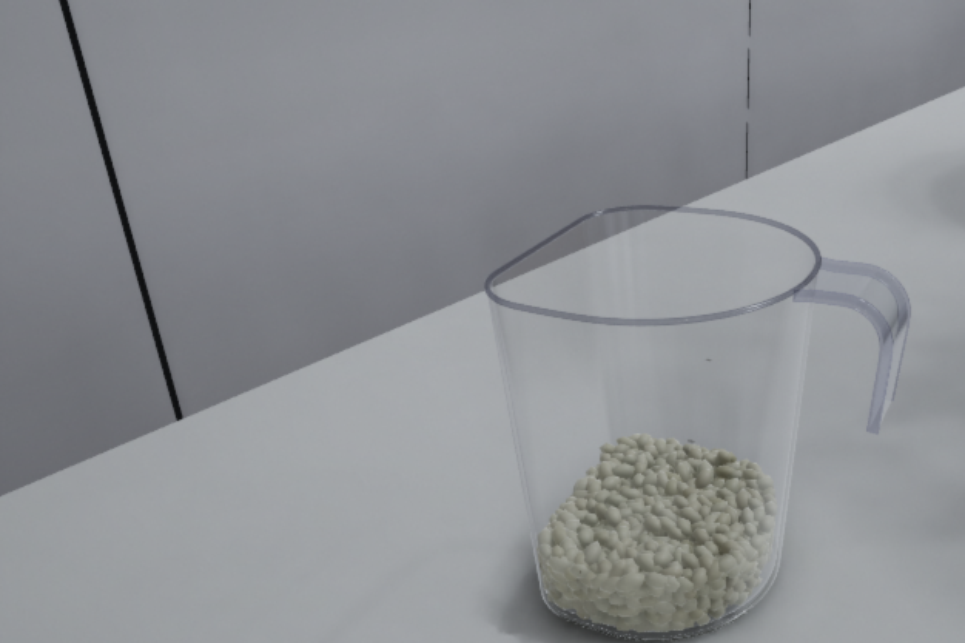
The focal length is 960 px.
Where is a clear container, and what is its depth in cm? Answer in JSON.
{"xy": [632, 432], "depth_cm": 18.2}
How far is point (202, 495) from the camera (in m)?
0.27
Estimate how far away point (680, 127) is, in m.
0.56
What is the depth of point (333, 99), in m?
0.38
